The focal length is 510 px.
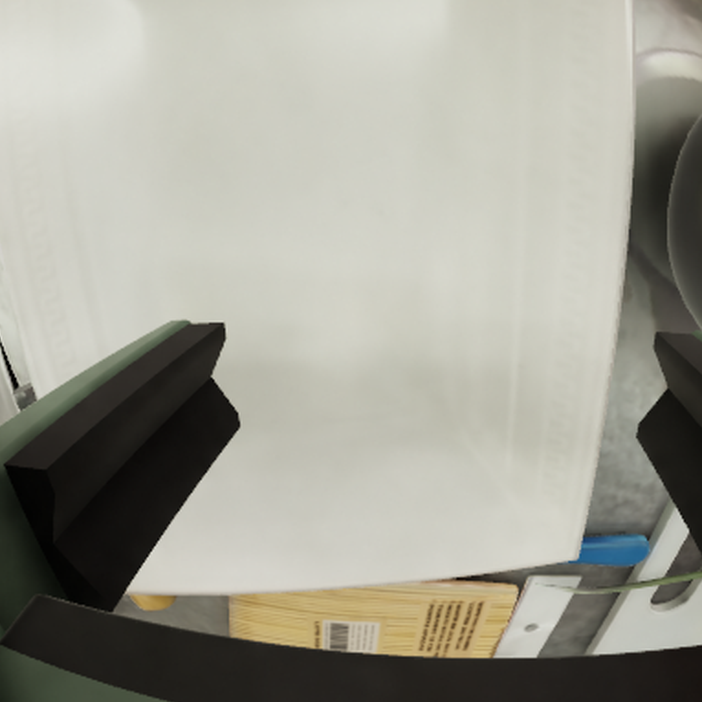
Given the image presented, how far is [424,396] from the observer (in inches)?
7.42

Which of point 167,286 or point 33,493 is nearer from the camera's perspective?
point 33,493

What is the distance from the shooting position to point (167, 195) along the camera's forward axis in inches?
6.47

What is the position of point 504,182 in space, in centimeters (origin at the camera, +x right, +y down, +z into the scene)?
(4.8, -5.6, 15.3)

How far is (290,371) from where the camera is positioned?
187 millimetres

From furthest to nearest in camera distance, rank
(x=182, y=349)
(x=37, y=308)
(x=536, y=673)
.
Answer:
(x=37, y=308)
(x=182, y=349)
(x=536, y=673)

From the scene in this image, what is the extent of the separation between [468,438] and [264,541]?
0.306 feet

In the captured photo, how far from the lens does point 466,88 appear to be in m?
0.146

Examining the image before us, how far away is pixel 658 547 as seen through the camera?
0.218 metres

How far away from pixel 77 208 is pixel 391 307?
0.117m

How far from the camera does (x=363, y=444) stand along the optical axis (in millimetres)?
194

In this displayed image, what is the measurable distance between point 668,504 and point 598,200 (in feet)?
0.552

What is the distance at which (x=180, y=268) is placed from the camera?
0.174 meters

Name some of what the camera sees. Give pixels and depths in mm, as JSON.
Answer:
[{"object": "white rectangular platter", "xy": [394, 164], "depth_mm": 159}, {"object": "small knife", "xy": [631, 548], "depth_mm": 215}]

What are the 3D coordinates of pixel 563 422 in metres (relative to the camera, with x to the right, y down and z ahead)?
(0.078, 0.025, 0.173)

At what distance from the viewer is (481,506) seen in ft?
0.633

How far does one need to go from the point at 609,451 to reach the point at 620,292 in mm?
92
